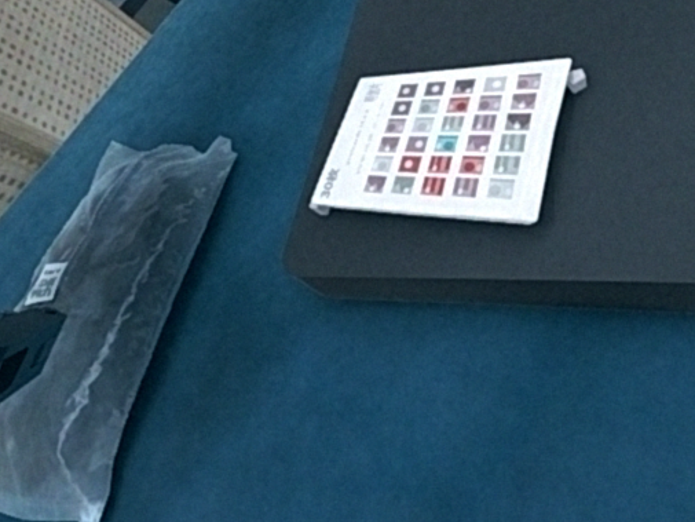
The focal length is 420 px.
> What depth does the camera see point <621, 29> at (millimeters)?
200 mm.
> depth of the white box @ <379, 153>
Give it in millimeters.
258 mm.
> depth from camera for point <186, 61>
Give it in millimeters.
605 mm.
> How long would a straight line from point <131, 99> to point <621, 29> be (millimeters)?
615 mm.
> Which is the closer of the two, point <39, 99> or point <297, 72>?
Point <297, 72>.
